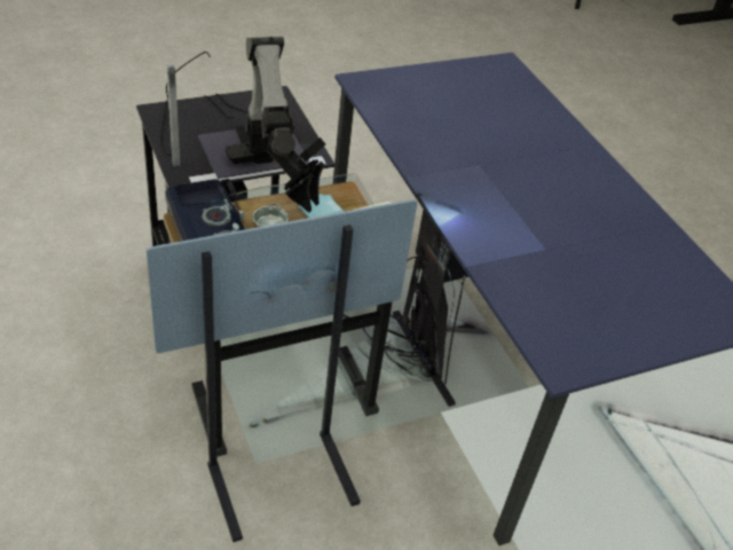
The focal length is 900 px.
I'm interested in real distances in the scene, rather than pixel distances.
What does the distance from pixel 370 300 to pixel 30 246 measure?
1561 millimetres

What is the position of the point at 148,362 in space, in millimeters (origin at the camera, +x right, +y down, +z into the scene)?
(-744, 299, 3054)

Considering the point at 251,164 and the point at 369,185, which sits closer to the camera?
the point at 251,164

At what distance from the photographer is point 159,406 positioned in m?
2.927

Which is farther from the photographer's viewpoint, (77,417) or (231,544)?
(77,417)

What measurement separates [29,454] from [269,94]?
1.335m

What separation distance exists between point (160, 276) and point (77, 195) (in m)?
1.656

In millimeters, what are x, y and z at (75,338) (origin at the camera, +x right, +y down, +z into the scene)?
(-1009, 220, 3099)

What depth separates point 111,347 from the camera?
3086mm

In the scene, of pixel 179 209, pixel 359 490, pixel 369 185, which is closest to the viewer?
pixel 179 209

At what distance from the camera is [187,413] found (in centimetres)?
291.8

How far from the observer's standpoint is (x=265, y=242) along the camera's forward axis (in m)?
2.234

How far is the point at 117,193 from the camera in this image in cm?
368.8

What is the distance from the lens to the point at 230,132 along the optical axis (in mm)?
2903

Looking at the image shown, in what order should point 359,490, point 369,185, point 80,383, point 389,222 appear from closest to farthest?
point 389,222 → point 359,490 → point 80,383 → point 369,185

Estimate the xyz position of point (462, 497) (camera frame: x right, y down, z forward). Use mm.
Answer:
(298, 694, 2787)

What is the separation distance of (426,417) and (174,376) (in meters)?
0.860

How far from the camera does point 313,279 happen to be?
7.851ft

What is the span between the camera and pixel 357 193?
274.5cm

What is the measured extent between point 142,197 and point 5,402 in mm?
1113

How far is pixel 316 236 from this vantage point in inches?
90.17

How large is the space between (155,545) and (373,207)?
1.167 m

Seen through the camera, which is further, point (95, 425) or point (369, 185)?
point (369, 185)
